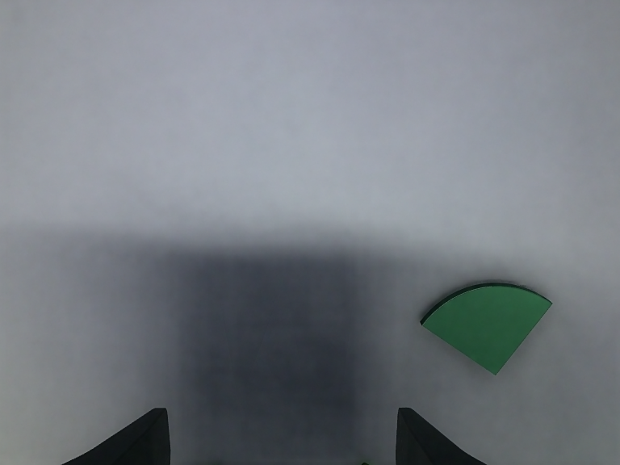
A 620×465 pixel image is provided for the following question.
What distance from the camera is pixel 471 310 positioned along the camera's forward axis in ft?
0.643

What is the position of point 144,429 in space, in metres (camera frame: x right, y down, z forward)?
(-0.033, 0.039, 0.142)

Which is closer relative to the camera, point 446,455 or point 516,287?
point 446,455

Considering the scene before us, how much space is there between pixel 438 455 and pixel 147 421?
0.197 feet

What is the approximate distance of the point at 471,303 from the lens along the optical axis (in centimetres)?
19.6

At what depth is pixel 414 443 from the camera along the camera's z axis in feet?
0.453

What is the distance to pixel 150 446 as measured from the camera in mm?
145

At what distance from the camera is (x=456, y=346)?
0.650ft

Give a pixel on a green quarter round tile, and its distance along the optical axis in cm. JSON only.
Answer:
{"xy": [464, 320], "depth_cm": 19.7}

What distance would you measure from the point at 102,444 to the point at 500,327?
0.365ft

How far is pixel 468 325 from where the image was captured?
197 mm

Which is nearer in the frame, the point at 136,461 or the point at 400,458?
the point at 136,461

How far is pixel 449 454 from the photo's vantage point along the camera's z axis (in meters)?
0.127

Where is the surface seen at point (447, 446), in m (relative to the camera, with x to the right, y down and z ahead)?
(0.025, 0.039, 0.131)

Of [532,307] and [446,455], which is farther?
[532,307]

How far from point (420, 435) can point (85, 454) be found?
0.061 meters

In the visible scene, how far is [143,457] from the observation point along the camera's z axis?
0.458ft

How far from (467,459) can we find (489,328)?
7.7 centimetres
